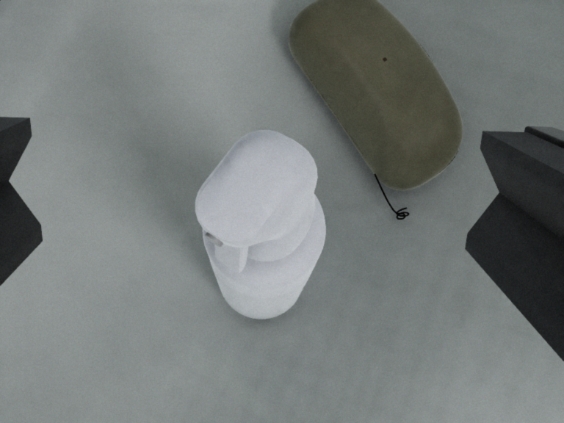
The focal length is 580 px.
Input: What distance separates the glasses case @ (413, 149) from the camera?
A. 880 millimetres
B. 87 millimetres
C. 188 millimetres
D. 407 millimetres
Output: D. 407 millimetres
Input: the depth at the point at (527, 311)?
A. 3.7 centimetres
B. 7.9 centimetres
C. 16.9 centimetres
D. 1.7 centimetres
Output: B. 7.9 centimetres
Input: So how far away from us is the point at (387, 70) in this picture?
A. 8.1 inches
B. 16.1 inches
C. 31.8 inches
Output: B. 16.1 inches
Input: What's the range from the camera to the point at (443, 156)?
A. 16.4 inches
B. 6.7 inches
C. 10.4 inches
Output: A. 16.4 inches
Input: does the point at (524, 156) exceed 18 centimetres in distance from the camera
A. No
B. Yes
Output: A. No
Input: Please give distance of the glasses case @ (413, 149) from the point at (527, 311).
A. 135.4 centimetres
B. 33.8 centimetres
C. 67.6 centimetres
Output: B. 33.8 centimetres
